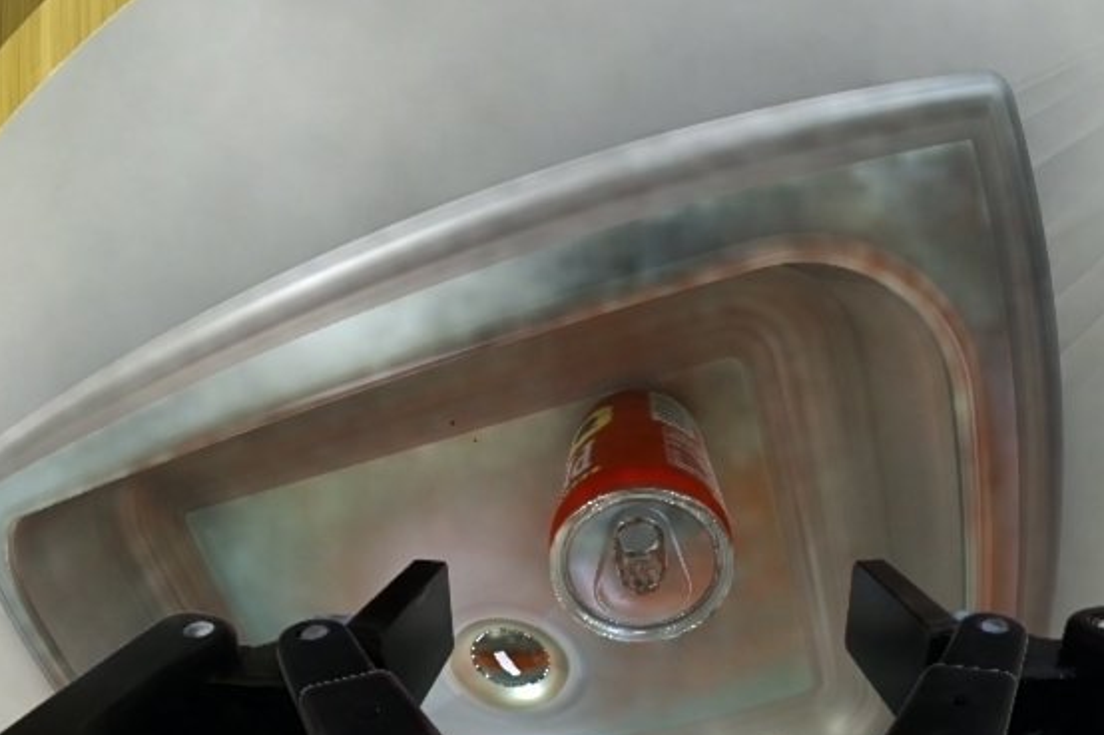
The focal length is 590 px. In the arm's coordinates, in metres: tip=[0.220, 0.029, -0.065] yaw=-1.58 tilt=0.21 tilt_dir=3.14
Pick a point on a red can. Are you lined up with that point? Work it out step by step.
Red can: at (632, 564)
Spot straight below the gripper: (644, 524)
Offset right in the image ≈ -0.004 m
Offset up in the image ≈ -0.013 m
Image right, in the arm's axes = (cos(yaw), sin(yaw)) = (cos(-1.58), sin(-1.58)) = (-0.009, -1.000)
Image up, in the arm's axes = (-sin(yaw), cos(yaw)) = (1.000, -0.009)
Move = offset right × image right + offset up × image up = -0.004 × (-0.009, -1.000) + (-0.013) × (1.000, -0.009) = (-0.013, 0.004) m
Goal = tip + move = (0.220, 0.029) + (-0.013, 0.004) = (0.207, 0.033) m
Distance to move = √((-0.013)² + 0.004²) = 0.014 m
Lined up (within 0.02 m)? 0.014 < 0.02, so yes
